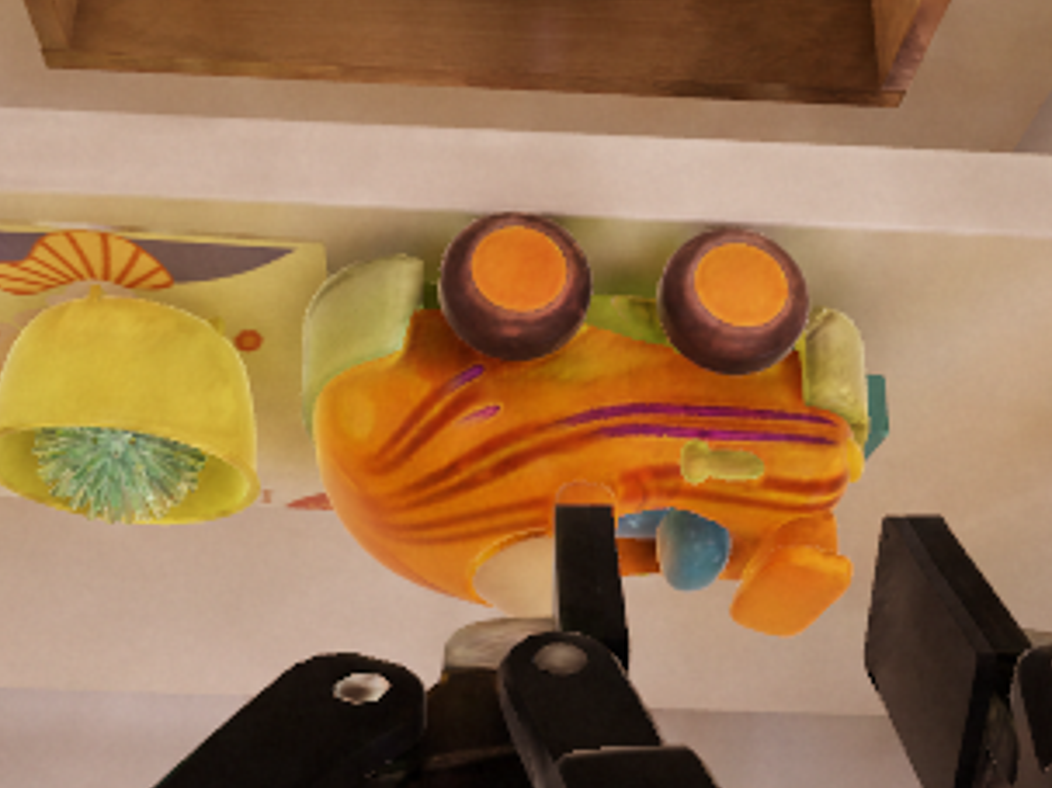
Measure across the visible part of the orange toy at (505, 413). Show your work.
True span: about 12.3 cm
Endpoints: (302, 398), (881, 442)
Span in pixels = sqrt((881 - 302)^2 + (442 - 398)^2) = 581 px
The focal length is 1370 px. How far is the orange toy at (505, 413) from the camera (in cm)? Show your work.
Depth = focal length * true span / span in pixels = 1370 * 12.3 / 581 = 29.0 cm
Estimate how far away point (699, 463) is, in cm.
27.0
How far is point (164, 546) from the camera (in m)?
0.45
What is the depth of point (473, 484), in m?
0.26
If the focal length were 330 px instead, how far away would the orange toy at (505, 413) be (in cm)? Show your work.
Depth = focal length * true span / span in pixels = 330 * 12.3 / 581 = 7.0 cm
